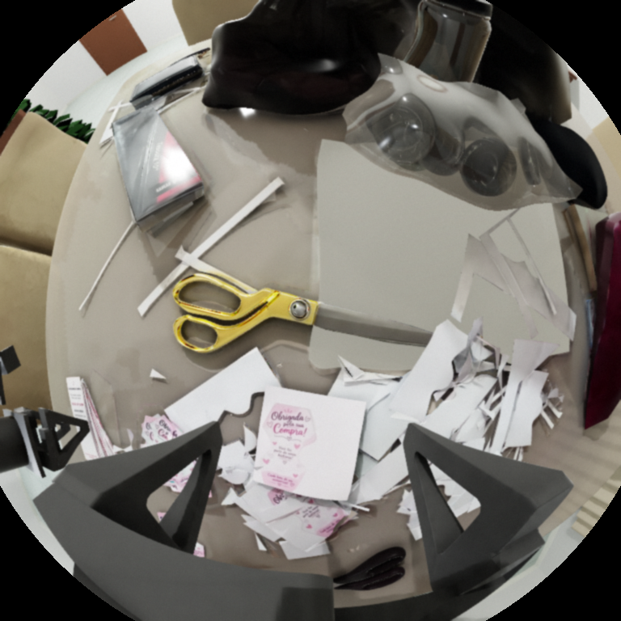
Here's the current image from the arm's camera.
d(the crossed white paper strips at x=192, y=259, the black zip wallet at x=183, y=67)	406 mm
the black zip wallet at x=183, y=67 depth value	244 mm
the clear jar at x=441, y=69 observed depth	146 mm
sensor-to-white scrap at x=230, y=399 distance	205 mm
